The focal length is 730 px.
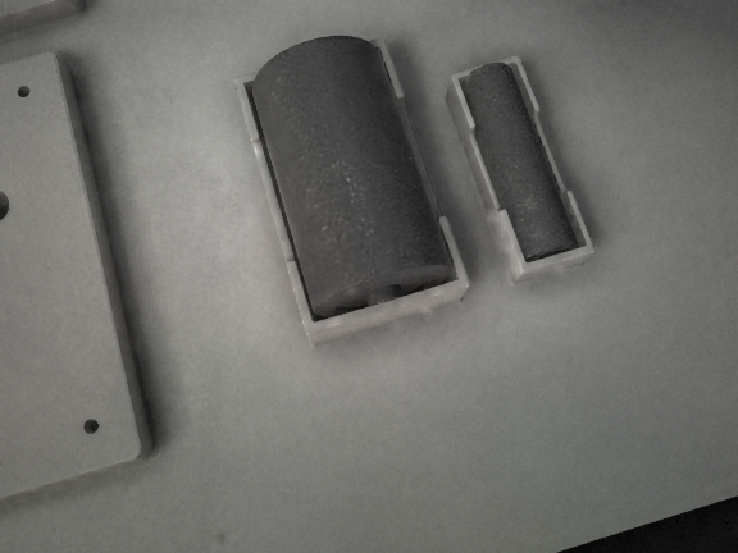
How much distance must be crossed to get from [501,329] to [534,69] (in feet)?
0.24

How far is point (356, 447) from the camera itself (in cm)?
17.6

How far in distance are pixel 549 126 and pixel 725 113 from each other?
4.7 centimetres

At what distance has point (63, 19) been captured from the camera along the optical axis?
0.671 feet

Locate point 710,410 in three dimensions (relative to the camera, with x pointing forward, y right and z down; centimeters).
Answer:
(17.5, 8.2, 3.2)

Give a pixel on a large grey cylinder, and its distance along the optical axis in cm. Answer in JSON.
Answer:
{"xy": [351, 263], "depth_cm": 15.3}

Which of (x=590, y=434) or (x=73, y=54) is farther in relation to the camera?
(x=73, y=54)

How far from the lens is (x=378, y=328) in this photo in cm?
18.2

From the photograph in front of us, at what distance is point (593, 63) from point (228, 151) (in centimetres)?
10.1

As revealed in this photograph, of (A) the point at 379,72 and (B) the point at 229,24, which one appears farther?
(B) the point at 229,24

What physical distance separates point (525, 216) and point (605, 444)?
5.8 centimetres

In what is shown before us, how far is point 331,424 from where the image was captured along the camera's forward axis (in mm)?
177

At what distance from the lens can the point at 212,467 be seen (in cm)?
17.6

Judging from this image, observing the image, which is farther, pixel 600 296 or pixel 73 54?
pixel 73 54

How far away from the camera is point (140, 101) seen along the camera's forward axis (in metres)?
0.20

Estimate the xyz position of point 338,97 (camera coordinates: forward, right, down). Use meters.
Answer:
(0.161, -0.007, -0.040)

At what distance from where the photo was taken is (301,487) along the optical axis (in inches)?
6.85

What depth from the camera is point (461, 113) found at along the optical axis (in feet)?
0.60
